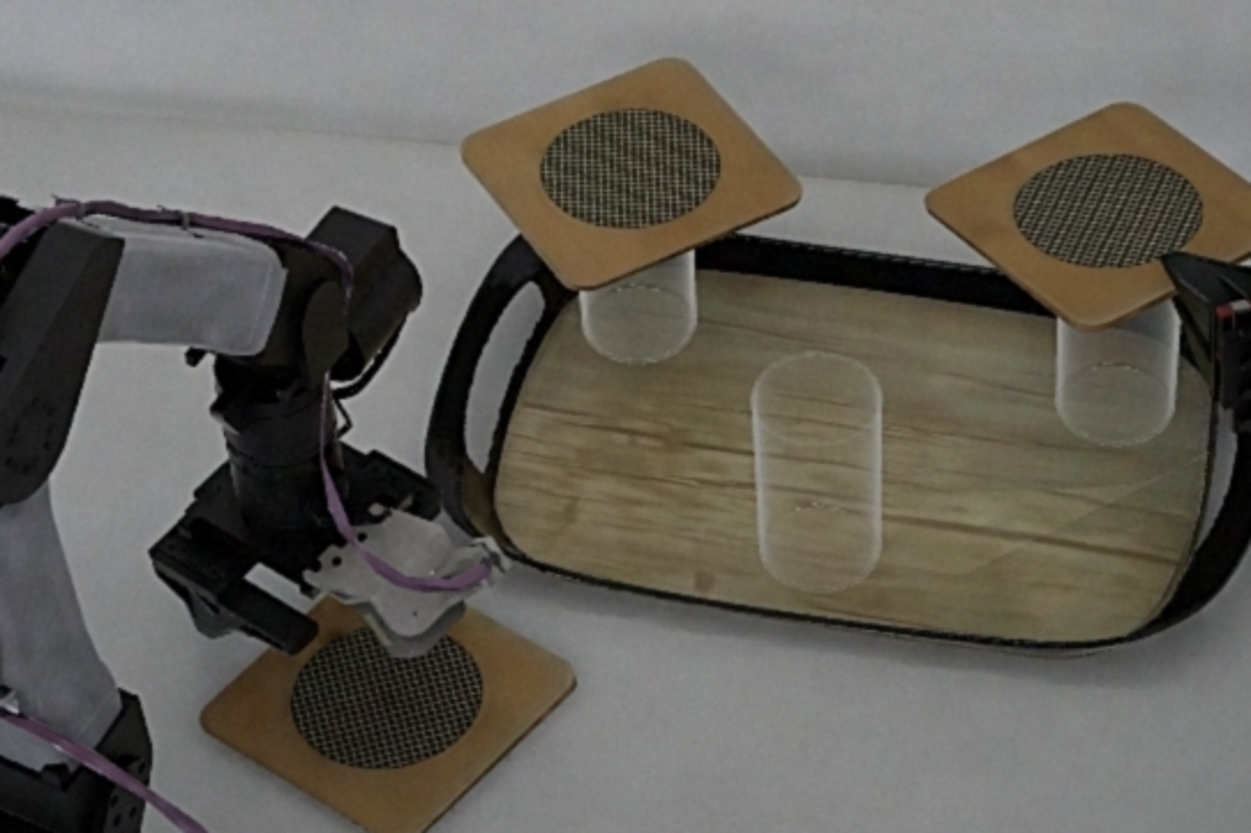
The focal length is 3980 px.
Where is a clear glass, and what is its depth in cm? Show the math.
Location: (834, 444)
Edge pixels: (817, 350), (817, 590)
Span in the image = 590 - 350 = 240 px
True span ≈ 13.1 cm
Distance from the camera = focal length × true span / span in the image = 3980 × 13.1 / 240 = 217.2 cm
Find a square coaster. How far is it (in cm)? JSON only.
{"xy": [1067, 213], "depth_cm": 214.8}
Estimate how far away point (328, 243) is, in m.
2.03
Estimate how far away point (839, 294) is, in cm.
232.5
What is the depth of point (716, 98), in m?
2.27
